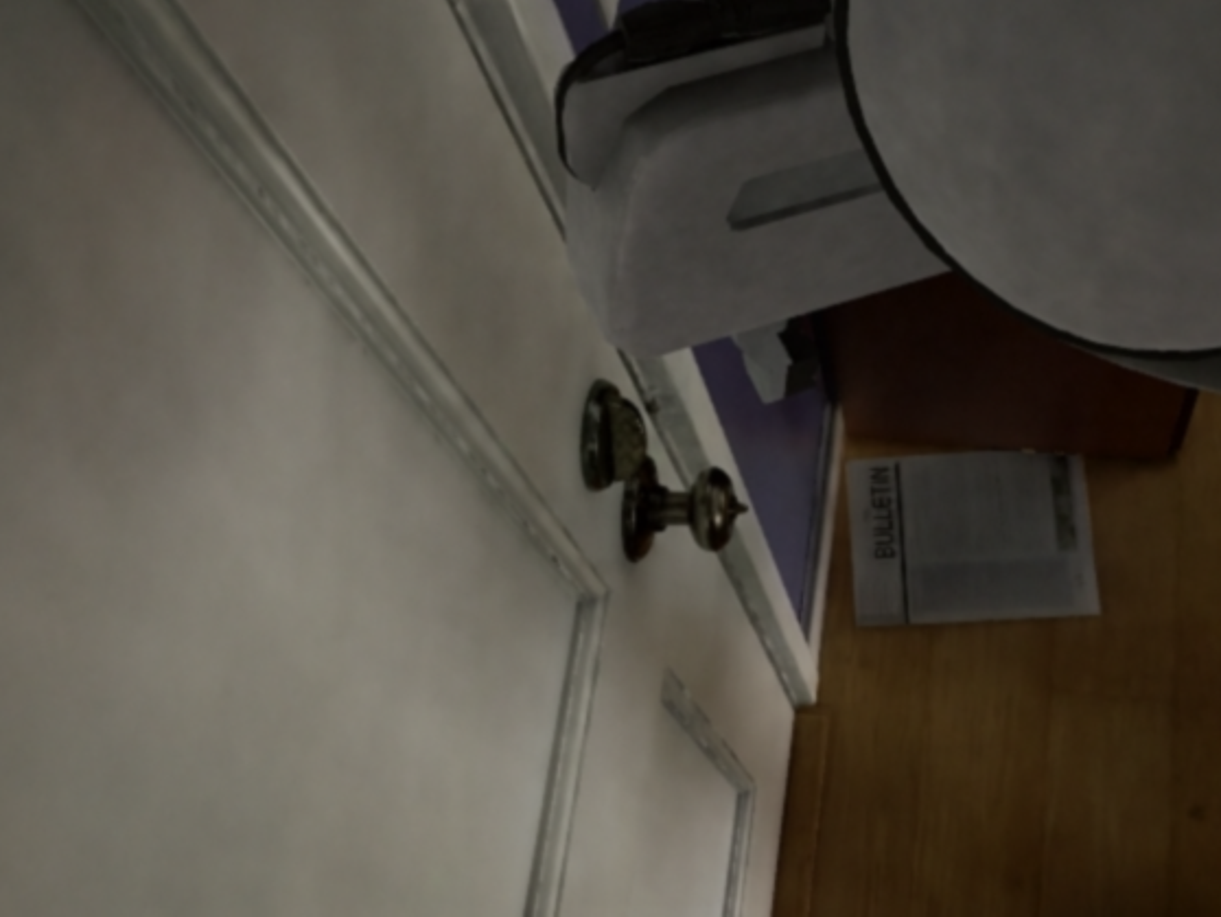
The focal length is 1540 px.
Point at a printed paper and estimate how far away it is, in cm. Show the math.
Location: (948, 537)
Endpoints: (851, 543), (1089, 530)
Size in the image = √((1089 − 851)² + (543 − 530)²) = 238 px
True size ≈ 28.1 cm
Depth = focal length × true size / size in the image = 1540 × 28.1 / 238 = 181.8 cm
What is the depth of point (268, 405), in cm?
51.3
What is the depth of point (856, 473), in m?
1.900
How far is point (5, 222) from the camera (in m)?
0.375
